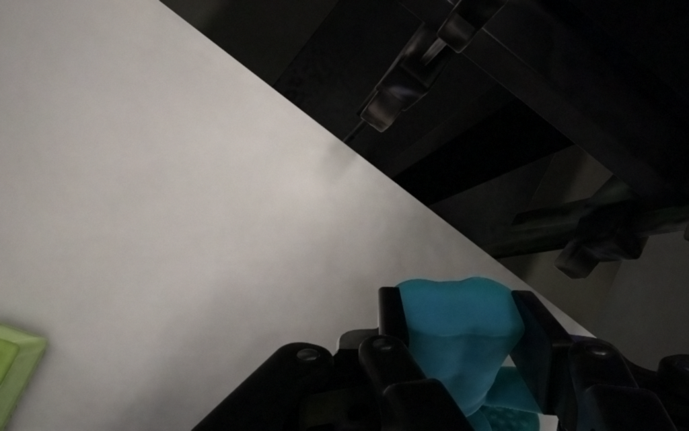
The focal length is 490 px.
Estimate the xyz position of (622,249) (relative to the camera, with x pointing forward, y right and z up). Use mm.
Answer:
(324, 184, -22)

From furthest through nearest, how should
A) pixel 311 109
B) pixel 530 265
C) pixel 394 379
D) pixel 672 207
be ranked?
pixel 530 265 > pixel 311 109 > pixel 672 207 > pixel 394 379

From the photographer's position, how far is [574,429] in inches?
4.69

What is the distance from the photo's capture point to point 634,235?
0.32 metres

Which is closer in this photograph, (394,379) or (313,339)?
(394,379)

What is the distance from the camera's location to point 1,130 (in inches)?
11.50

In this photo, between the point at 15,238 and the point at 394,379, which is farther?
the point at 15,238

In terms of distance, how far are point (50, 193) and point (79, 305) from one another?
2.72 inches

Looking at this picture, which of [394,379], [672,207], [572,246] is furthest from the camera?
[572,246]

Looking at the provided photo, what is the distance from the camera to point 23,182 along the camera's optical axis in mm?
291

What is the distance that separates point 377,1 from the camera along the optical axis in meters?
0.86

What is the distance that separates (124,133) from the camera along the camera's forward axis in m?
0.31

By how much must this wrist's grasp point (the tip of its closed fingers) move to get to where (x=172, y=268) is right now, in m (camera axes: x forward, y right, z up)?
(0.141, -0.144, 0.000)

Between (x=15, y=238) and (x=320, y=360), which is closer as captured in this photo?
(x=320, y=360)

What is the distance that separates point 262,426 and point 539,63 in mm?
262

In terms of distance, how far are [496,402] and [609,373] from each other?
6.8cm

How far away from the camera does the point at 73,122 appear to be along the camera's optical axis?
0.30 meters

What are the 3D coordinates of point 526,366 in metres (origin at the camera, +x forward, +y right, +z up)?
(0.146, 0.054, -0.045)

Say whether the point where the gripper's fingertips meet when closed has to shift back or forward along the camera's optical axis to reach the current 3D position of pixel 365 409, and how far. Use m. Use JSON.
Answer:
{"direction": "back", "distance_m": 0.050}

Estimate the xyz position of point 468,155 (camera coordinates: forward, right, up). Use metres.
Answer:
(0.548, 0.139, 0.067)

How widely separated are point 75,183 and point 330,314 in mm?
180

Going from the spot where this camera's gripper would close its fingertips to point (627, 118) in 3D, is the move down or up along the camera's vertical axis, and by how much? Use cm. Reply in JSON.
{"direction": "up", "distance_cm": 9.1}

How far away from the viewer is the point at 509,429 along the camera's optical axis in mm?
188

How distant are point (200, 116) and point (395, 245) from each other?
16.2cm

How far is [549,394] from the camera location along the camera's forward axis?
5.09 inches

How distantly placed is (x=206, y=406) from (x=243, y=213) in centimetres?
12.2

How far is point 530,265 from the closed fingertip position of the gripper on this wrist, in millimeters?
1020
